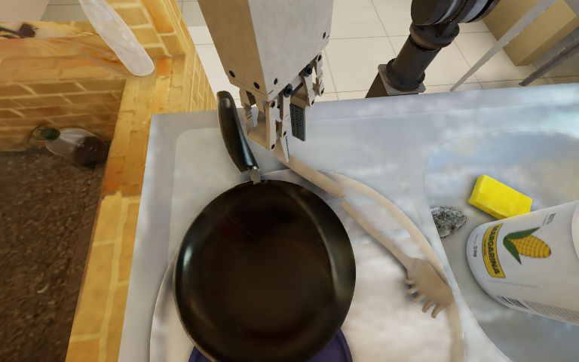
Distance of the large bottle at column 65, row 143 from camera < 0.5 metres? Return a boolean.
false
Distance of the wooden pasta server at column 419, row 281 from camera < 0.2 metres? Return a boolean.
false
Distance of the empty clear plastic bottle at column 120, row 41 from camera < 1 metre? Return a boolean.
true
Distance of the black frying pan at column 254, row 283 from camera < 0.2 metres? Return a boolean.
false
